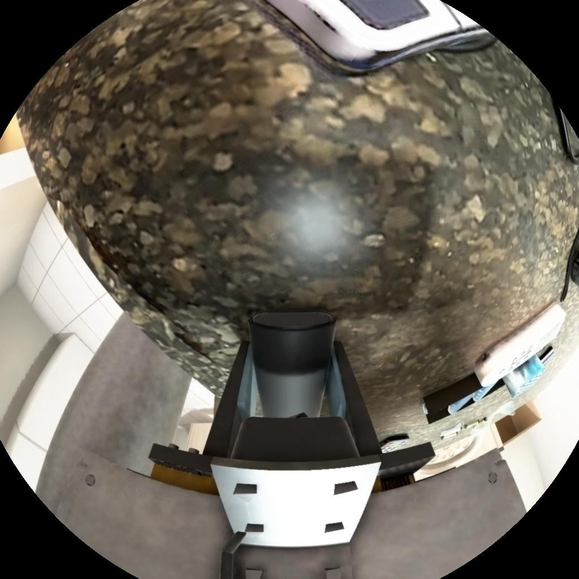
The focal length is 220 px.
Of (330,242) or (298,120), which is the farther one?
(330,242)

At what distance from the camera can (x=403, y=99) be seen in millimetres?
58

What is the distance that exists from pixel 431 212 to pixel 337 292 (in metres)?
0.06

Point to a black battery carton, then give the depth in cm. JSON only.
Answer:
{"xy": [440, 398], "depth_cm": 18.1}

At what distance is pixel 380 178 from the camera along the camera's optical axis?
0.08 m

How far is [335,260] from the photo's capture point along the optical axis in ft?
0.34

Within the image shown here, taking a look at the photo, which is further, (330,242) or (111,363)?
(111,363)

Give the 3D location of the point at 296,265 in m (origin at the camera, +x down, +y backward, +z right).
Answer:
(-0.011, -0.105, 0.003)

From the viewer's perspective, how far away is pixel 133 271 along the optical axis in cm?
10.6

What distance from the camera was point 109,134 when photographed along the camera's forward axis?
0.204ft

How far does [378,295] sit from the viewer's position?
11.4cm

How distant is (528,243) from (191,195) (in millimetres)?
205

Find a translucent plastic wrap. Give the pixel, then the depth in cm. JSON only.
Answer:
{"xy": [509, 407], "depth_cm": 28.4}

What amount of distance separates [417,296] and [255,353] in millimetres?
93

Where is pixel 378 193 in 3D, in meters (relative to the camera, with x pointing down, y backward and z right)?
(-0.040, -0.083, 0.037)

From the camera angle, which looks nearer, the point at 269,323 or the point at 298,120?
the point at 298,120

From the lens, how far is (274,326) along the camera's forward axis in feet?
0.30

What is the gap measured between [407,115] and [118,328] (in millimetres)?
362

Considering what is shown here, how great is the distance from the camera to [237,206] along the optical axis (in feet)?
0.29

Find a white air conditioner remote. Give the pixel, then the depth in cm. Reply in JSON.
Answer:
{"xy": [519, 341], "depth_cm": 12.8}
